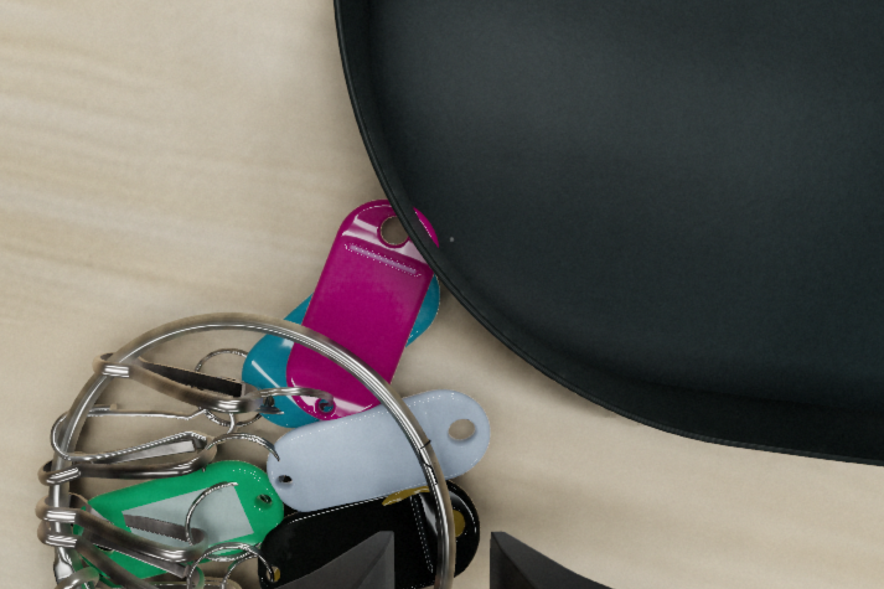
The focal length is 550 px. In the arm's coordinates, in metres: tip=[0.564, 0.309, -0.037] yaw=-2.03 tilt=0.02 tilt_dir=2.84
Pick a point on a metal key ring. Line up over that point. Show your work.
Metal key ring: pixel (389, 460)
Where the gripper would land: (441, 546)
Offset right in the image ≈ -0.011 m
Offset up in the image ≈ 0.013 m
Image right, in the arm's axes = (cos(yaw), sin(yaw)) = (cos(-2.03), sin(-2.03)) = (-0.443, -0.896)
Image up, in the arm's axes = (-sin(yaw), cos(yaw)) = (0.896, -0.443)
Move = offset right · image right + offset up · image up = -0.011 · (-0.443, -0.896) + 0.013 · (0.896, -0.443) = (0.017, 0.004) m
New position = tip + move = (0.564, 0.309) + (0.017, 0.004) = (0.581, 0.313) m
Length of the move = √(0.017² + 0.004²) = 0.017 m
Lined up before moving (within 0.02 m)? 0.017 < 0.02, so yes
